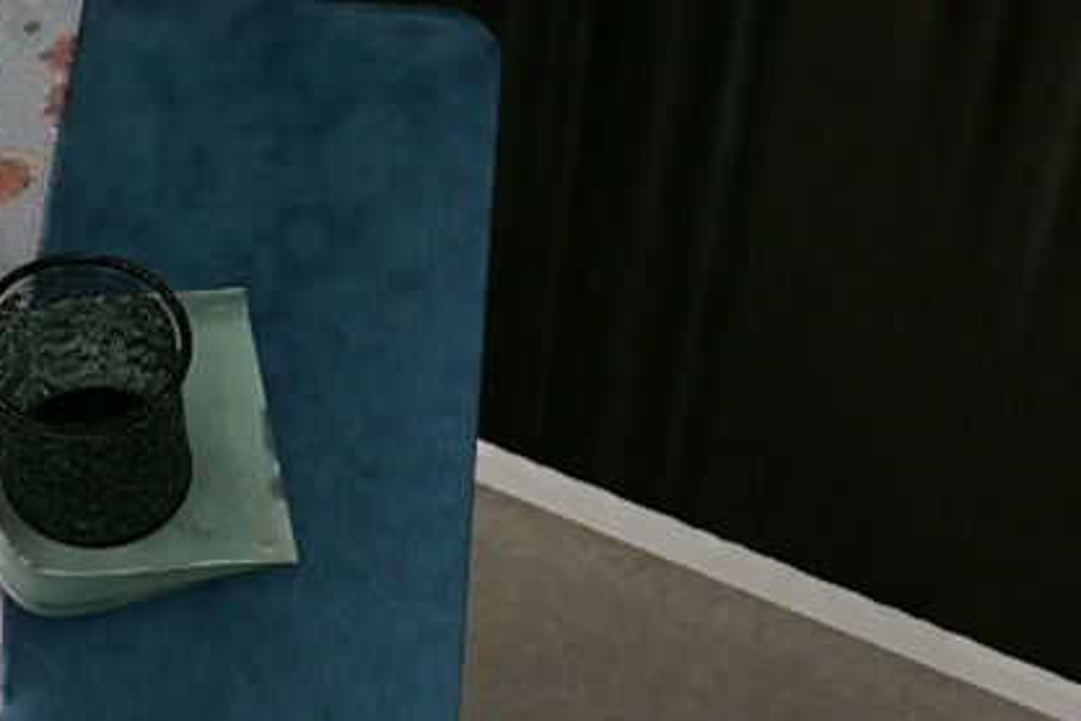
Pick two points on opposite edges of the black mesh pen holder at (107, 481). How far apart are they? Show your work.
Real span ≈ 12.8 cm
Opposite edges: (79, 252), (79, 547)
Span in pixels = 547 - 252 = 295 px
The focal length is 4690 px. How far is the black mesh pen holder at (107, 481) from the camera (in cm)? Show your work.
Distance from the camera = focal length × real span / span in pixels = 4690 × 12.8 / 295 = 203.5 cm
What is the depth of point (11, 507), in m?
2.018
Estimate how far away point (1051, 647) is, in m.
2.732
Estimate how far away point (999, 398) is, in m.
2.567
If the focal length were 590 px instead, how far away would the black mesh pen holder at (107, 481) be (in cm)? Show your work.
Distance from the camera = focal length × real span / span in pixels = 590 × 12.8 / 295 = 25.6 cm
